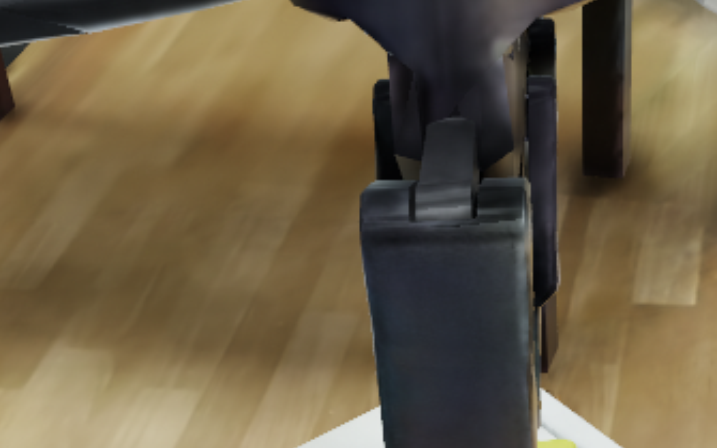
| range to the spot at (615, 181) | 0.743 m. |
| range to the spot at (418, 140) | 0.265 m. |
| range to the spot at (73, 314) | 0.693 m. |
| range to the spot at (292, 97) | 0.855 m. |
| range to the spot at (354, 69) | 0.877 m. |
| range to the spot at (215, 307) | 0.686 m. |
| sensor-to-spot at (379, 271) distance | 0.245 m. |
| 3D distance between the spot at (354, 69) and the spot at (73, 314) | 0.259 m. |
